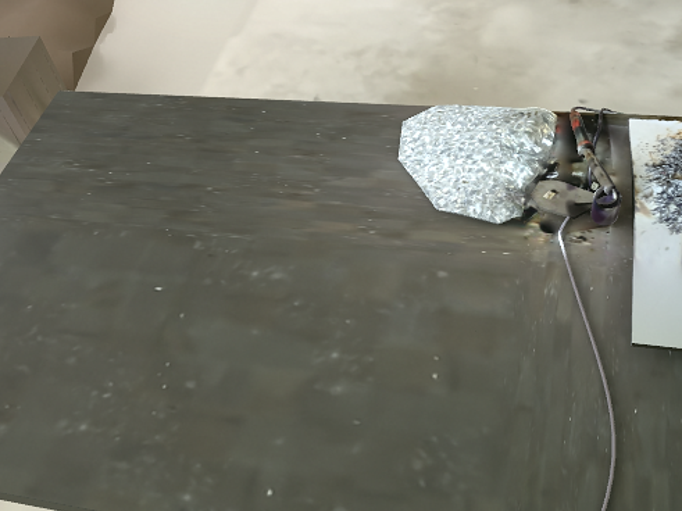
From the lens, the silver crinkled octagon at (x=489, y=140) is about 150 cm away.
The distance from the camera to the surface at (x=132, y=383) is 131 cm.
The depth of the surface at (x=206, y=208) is 154 cm.
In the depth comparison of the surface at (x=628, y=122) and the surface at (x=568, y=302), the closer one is the surface at (x=568, y=302).
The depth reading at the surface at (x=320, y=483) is 115 cm.
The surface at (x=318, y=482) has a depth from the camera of 115 cm.
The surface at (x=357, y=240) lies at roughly 143 cm from the camera.
